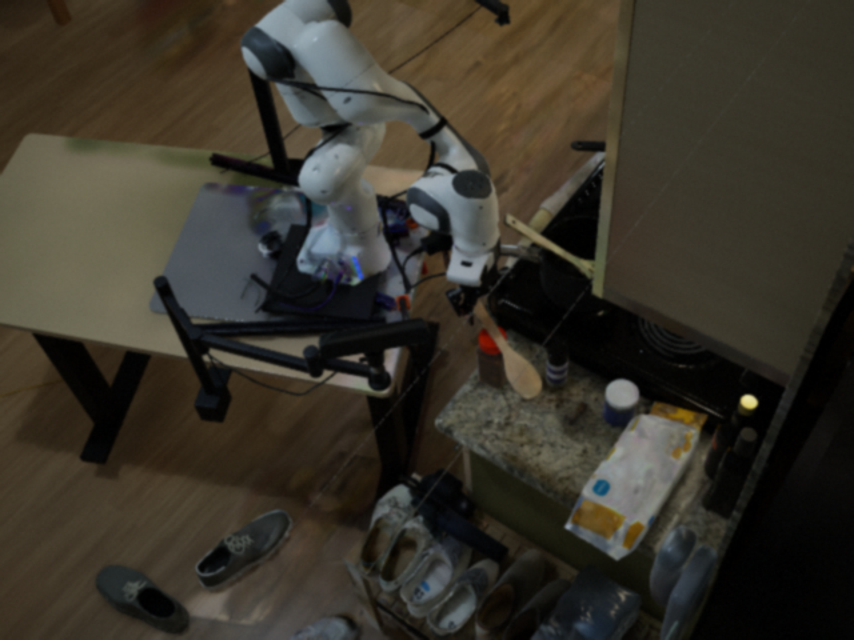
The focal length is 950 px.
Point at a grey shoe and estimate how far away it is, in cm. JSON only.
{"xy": [244, 556], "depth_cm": 263.6}
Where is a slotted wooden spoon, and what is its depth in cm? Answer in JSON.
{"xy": [521, 230], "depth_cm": 195.2}
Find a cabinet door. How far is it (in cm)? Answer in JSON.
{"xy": [617, 102], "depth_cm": 110.2}
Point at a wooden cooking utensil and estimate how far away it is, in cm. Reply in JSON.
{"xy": [531, 380], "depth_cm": 182.6}
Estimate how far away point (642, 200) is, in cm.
119.5
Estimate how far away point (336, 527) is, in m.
2.76
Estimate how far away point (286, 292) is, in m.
2.21
